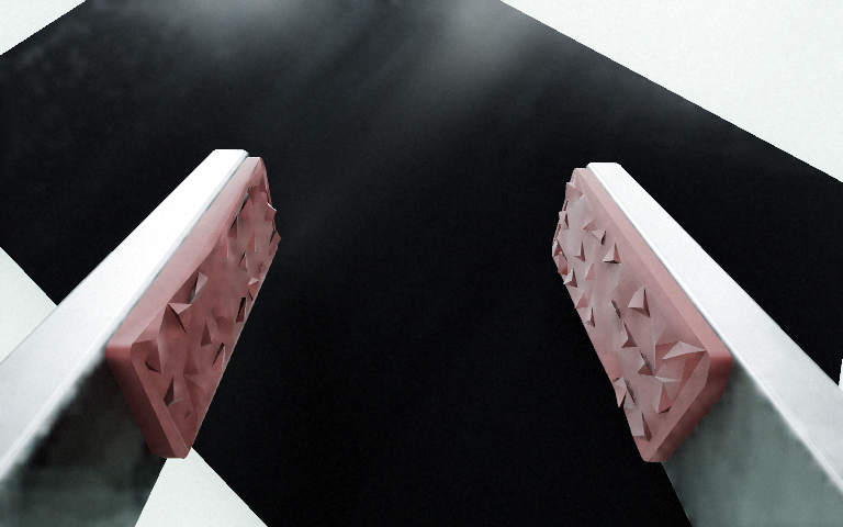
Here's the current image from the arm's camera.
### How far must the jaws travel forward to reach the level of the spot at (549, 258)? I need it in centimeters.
0.6 cm

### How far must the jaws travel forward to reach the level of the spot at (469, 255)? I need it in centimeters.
0.7 cm

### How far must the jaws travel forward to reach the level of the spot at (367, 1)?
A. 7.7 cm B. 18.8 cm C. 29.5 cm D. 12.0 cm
A.

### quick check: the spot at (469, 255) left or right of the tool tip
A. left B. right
B.

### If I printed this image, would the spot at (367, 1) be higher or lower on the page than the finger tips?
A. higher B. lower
A.

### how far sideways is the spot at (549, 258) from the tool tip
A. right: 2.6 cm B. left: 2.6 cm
A.

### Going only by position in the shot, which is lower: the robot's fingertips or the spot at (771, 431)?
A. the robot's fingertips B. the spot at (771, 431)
B.

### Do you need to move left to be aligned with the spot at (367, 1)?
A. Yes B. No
A.

